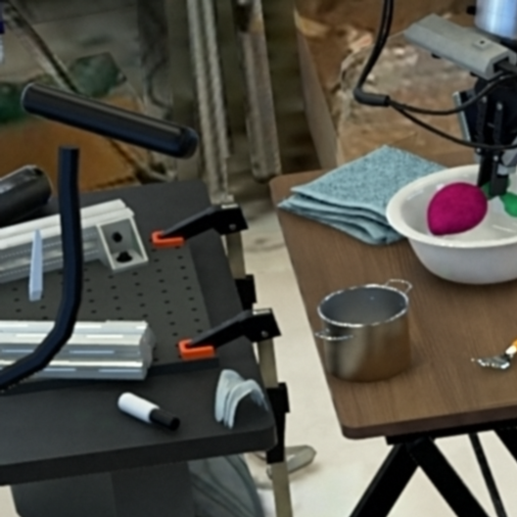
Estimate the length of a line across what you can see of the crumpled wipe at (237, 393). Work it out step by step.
Physical size ≈ 4.6 cm
Edges: (215, 404), (257, 384)
Size in the image = sqrt((257 - 215)^2 + (404 - 384)^2) = 47 px
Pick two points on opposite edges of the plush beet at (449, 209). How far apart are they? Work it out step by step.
Physical size ≈ 6.4 cm
Edges: (426, 209), (487, 209)
Size in the image = 487 - 426 = 61 px
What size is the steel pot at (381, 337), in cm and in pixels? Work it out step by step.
Physical size ≈ 9.5 cm
Edges: (319, 332), (409, 331)
Size in the image = sqrt((409 - 319)^2 + (332 - 331)^2) = 90 px
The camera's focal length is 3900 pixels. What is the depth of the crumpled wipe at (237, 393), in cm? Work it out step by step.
Distance = focal length * physical size / size in the image = 3900 * 4.6 / 47 = 381.7 cm
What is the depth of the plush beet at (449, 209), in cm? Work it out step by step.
Distance = focal length * physical size / size in the image = 3900 * 6.4 / 61 = 409.2 cm
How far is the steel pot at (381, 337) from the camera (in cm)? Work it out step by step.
Distance = focal length * physical size / size in the image = 3900 * 9.5 / 90 = 411.7 cm
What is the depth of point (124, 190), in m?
4.321
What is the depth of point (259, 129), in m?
5.848
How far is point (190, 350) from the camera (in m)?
3.928
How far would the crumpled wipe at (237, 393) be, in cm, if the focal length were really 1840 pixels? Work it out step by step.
Distance = focal length * physical size / size in the image = 1840 * 4.6 / 47 = 180.1 cm
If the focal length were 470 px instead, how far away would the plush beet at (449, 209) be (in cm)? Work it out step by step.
Distance = focal length * physical size / size in the image = 470 * 6.4 / 61 = 49.3 cm
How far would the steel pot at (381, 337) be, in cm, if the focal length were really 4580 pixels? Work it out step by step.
Distance = focal length * physical size / size in the image = 4580 * 9.5 / 90 = 483.4 cm
